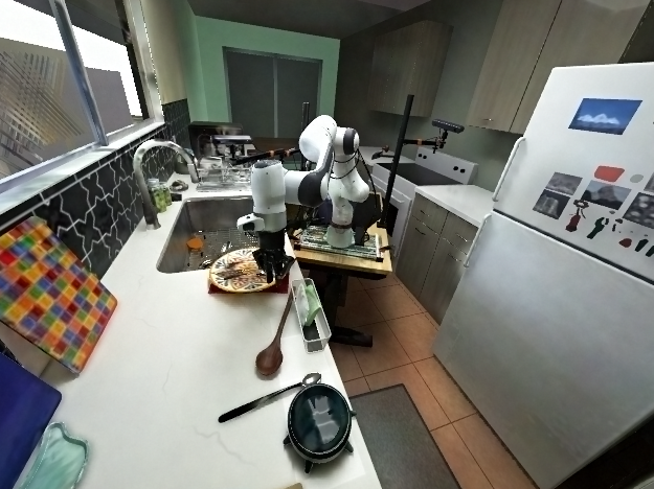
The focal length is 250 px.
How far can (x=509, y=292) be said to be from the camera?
119.8cm

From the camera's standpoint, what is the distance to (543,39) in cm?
128.6

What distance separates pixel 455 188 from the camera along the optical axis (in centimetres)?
204.1

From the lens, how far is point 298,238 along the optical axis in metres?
1.440

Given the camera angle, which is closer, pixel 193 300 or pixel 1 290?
pixel 1 290

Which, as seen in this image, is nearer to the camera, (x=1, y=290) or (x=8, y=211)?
(x=1, y=290)

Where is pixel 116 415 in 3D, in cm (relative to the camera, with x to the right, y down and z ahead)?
(-42.1, 33.7, 52.1)

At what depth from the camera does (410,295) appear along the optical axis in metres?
2.267

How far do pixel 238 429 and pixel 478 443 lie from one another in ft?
4.689

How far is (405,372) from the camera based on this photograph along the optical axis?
165.5 cm

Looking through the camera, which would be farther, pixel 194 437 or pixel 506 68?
pixel 506 68

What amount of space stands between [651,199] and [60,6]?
194.7 centimetres

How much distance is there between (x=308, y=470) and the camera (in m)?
0.472

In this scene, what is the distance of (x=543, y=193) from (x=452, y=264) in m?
0.838

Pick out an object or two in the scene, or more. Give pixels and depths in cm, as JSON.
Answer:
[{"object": "dark round dish", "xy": [318, 424], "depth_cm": 52.1}, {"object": "multicolour checkered board", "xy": [47, 302], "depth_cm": 54.2}, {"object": "brown wooden spoon", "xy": [270, 357], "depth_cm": 64.6}, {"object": "clear plastic bin", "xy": [318, 334], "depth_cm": 71.8}, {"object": "painted plate", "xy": [249, 284], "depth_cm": 83.6}]

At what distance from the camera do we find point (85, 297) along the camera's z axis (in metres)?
0.640

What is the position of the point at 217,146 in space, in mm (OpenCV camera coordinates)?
(-970, -874, 2112)

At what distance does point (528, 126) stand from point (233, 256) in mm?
1315
